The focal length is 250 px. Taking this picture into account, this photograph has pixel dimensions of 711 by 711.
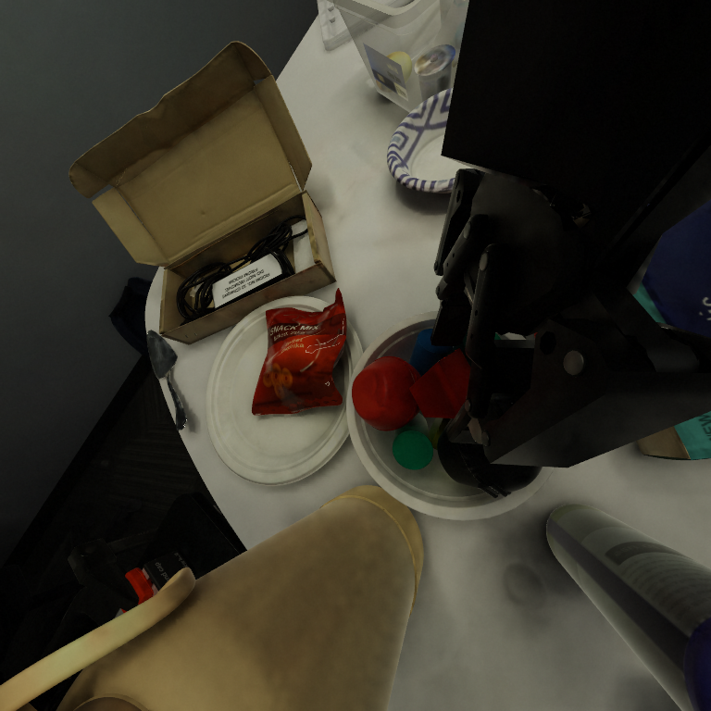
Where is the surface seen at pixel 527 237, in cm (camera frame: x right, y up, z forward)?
(5.2, 3.6, 7.6)

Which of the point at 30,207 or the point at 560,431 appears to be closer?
the point at 560,431

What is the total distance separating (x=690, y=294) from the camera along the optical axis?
0.17 m

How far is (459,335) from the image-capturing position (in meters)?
0.18

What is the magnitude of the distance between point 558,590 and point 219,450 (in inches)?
13.24

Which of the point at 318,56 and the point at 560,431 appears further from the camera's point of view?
the point at 318,56

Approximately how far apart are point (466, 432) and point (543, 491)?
14.0cm

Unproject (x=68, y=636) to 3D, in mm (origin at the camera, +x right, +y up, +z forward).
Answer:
(-323, -315, 284)

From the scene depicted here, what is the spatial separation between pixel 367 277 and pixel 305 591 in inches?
11.56

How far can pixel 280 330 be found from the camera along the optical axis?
0.29 m

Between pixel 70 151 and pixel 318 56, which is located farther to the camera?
pixel 70 151

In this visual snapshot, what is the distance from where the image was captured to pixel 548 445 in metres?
0.07

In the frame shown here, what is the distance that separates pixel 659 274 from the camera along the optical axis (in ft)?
0.59

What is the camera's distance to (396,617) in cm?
12.7

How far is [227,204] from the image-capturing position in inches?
14.08

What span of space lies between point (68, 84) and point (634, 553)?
1864mm

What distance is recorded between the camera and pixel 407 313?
0.941 ft
